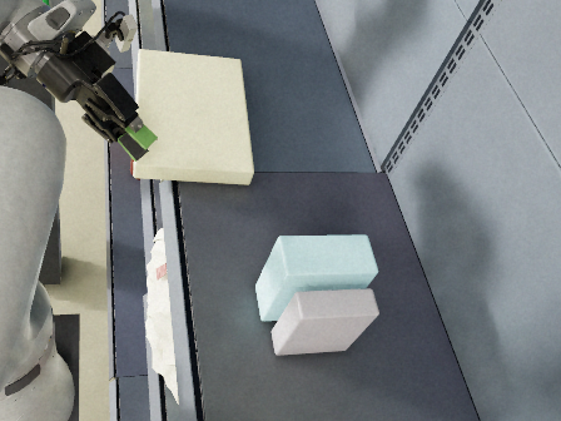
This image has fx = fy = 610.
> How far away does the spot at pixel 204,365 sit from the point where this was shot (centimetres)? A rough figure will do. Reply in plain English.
Somewhere near 77 centimetres.
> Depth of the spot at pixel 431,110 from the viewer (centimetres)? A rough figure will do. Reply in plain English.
Around 91 centimetres.
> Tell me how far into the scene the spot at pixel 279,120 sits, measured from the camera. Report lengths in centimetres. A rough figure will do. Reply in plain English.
Maybe 106 centimetres.
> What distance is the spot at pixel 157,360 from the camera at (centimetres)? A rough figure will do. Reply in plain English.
Close to 110 centimetres.
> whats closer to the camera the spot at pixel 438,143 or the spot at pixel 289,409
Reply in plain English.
the spot at pixel 289,409
